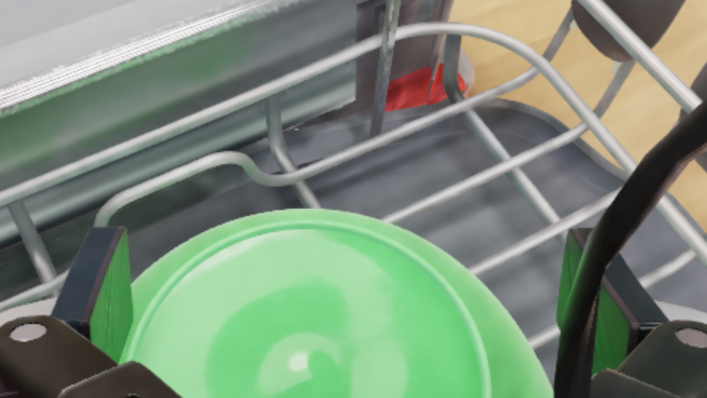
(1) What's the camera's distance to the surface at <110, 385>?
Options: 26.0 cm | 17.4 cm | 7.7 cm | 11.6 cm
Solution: 11.6 cm
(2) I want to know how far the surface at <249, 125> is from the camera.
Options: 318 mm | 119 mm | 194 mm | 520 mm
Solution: 318 mm
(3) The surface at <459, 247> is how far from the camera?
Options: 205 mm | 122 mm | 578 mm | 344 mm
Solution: 344 mm
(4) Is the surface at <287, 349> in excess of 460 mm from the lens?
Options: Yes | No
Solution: No
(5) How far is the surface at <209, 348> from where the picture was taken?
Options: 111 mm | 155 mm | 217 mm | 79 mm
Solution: 217 mm
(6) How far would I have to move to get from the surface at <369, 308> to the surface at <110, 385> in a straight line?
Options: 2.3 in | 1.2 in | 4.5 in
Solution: 4.5 in
